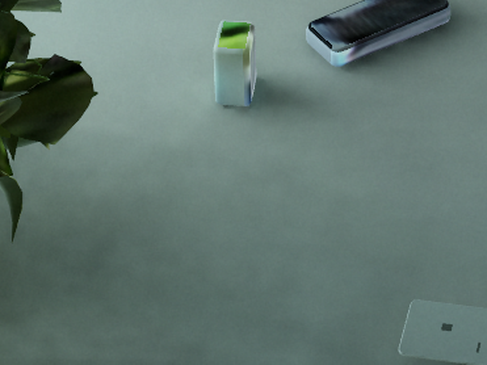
How far does the small white box near x=240, y=84 extend at its longest? Use a full sentence. Answer: The actual length of the small white box near x=240, y=84 is close to 0.07 metres.
